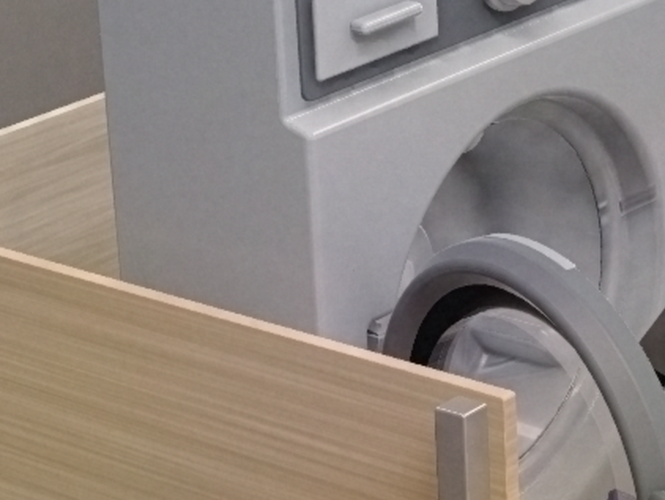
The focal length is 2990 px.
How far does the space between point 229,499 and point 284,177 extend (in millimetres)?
184

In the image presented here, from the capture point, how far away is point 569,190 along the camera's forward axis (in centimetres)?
186.4

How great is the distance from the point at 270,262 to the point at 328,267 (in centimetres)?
3.6

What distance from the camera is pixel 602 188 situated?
184.4cm

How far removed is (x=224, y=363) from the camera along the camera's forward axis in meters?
1.614

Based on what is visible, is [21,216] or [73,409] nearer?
[73,409]

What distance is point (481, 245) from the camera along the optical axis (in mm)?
1539

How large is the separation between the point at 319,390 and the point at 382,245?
0.362ft

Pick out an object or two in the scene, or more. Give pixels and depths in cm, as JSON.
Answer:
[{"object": "washing machine soap drawer", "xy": [363, 19], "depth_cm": 160.2}]

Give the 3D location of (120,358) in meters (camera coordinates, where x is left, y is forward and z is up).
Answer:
(0.119, 1.672, -0.061)

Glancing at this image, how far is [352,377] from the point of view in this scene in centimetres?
155.1

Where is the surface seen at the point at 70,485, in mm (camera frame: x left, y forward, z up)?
(152, 1736, -136)

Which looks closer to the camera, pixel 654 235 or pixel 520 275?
pixel 520 275

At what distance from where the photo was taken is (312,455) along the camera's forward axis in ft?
5.214

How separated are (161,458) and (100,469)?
55 mm

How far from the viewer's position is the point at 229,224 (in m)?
1.640

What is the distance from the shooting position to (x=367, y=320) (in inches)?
64.80

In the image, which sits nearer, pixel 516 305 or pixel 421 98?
pixel 516 305
